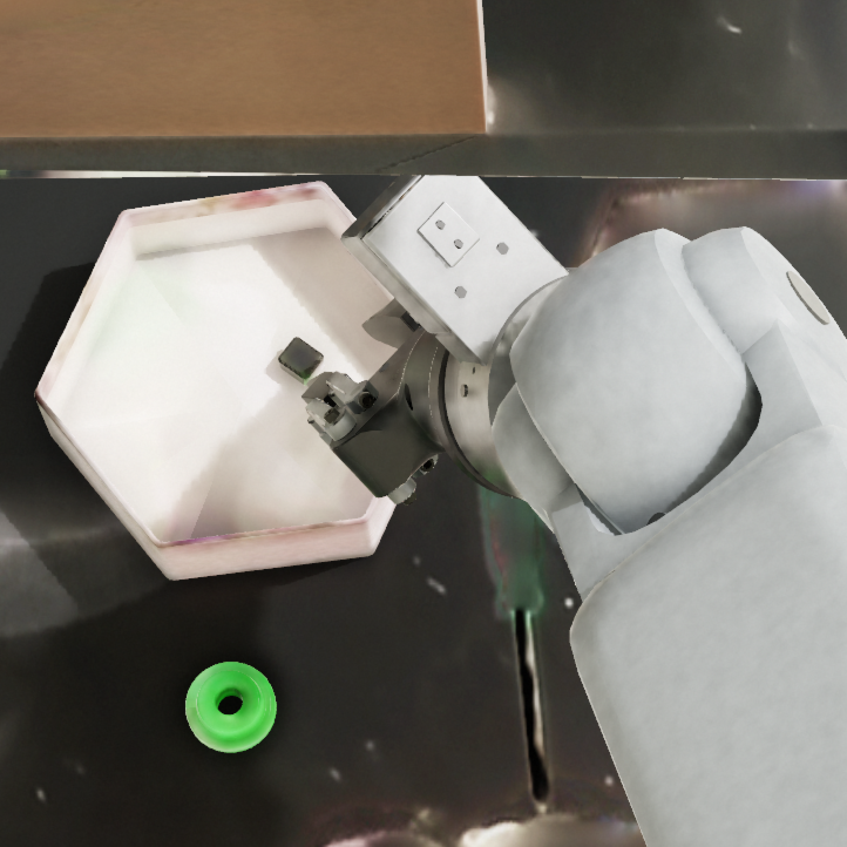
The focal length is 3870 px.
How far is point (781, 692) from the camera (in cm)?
97.1
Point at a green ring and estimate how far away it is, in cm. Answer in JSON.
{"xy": [257, 690], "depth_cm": 139.6}
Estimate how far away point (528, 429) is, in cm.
110.0
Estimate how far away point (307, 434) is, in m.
1.434
